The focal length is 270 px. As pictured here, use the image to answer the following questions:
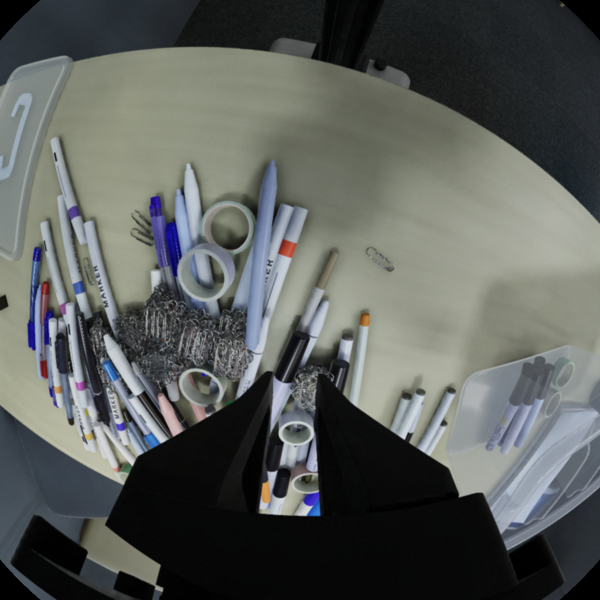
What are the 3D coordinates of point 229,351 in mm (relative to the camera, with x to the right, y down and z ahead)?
(-56, 41, 208)

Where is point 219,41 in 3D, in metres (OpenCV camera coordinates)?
(-0.329, -1.055, 0.728)

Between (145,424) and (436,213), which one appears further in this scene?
(145,424)

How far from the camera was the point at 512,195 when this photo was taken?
0.204m

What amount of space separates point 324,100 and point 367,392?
10.80 inches

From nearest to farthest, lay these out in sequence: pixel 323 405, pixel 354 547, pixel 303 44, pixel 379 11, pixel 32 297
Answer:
pixel 354 547 → pixel 323 405 → pixel 32 297 → pixel 379 11 → pixel 303 44

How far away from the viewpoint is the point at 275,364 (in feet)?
0.820

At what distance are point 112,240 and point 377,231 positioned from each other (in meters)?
0.245

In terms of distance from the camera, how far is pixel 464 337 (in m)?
0.244

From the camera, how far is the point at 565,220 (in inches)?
8.17

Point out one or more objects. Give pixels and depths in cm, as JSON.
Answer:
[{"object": "white pen", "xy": [194, 232], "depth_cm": 20.6}, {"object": "white marker", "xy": [67, 231], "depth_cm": 20.3}, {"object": "red-capped pen", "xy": [42, 358], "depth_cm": 24.2}, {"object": "lavender tape roll", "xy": [184, 269], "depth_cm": 20.2}]

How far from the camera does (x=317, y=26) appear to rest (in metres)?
0.712

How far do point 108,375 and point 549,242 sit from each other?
491 millimetres

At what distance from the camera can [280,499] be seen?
10.78 inches

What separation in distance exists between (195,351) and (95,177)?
202mm

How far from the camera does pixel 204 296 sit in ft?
0.677

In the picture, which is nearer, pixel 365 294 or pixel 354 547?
pixel 354 547

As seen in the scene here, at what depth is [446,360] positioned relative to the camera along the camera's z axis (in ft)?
0.823
